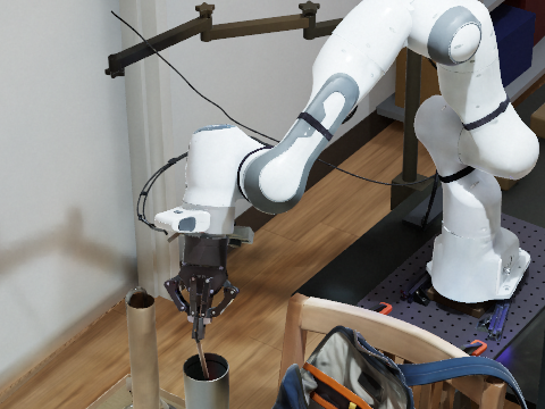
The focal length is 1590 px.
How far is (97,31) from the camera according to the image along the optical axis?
13.158 feet

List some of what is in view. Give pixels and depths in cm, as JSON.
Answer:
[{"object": "tall brown cylinder", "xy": [148, 397], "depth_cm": 283.0}, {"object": "blue bag", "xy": [368, 381], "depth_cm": 294.5}]

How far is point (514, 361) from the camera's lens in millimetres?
3023

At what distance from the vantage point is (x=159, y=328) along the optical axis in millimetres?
4401

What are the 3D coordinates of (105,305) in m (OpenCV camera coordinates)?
(-0.465, 0.279, 4.427)

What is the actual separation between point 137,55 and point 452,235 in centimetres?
70.4

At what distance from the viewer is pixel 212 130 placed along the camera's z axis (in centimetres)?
260.9

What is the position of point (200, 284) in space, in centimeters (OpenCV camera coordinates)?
(-12.0, 13.4, 265.9)

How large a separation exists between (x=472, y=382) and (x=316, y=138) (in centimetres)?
60.8

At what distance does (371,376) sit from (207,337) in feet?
4.83

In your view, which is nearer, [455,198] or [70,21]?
[455,198]

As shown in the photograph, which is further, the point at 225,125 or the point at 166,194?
the point at 166,194

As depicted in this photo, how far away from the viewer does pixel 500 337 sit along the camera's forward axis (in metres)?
3.05

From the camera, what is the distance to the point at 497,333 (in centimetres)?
304.5

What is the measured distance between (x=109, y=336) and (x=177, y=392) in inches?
12.21

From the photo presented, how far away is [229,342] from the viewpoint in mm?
4347

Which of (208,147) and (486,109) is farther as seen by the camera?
(486,109)

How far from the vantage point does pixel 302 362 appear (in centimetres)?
312.6
